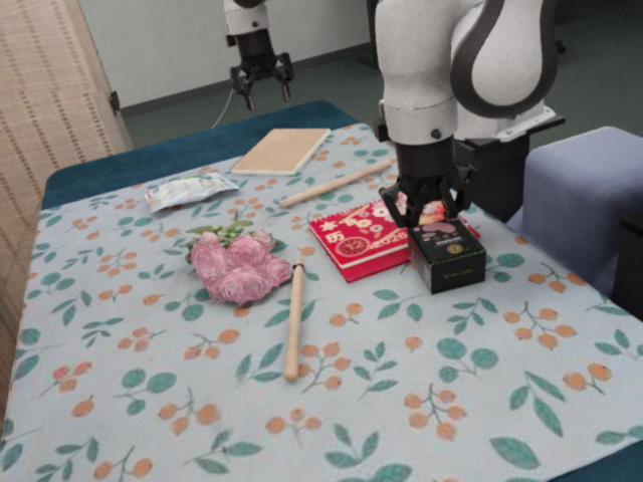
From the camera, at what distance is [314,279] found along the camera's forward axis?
78.1cm

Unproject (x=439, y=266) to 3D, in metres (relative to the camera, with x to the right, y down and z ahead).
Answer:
(0.149, 0.032, 0.687)

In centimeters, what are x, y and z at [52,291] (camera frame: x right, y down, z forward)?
(-42.4, 8.0, 86.1)

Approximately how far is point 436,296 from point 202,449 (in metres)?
0.340

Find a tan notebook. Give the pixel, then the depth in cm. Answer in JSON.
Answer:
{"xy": [300, 143], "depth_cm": 118.9}

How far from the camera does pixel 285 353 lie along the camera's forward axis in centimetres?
66.3

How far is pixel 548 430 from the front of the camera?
20.52 inches

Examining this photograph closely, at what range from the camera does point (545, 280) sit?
0.703 m

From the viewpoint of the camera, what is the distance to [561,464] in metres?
0.490

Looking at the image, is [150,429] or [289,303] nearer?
[150,429]

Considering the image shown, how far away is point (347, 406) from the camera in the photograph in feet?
1.910

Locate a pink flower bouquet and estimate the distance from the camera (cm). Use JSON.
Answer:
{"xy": [248, 274], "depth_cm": 73.5}

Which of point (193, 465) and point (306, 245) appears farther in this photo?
point (306, 245)

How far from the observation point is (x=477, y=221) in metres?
0.843

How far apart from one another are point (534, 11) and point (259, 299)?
48.4 centimetres

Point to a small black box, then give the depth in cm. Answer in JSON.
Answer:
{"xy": [433, 249], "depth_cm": 70.5}

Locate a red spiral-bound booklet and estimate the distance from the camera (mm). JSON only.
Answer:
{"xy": [362, 241], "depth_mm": 822}

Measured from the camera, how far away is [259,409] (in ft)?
1.960

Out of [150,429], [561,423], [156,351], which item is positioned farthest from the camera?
[156,351]

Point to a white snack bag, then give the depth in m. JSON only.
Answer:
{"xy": [159, 200], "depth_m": 1.034}

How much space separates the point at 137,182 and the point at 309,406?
766 millimetres

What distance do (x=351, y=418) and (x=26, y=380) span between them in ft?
1.399

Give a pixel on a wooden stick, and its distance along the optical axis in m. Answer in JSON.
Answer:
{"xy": [291, 366], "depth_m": 0.623}
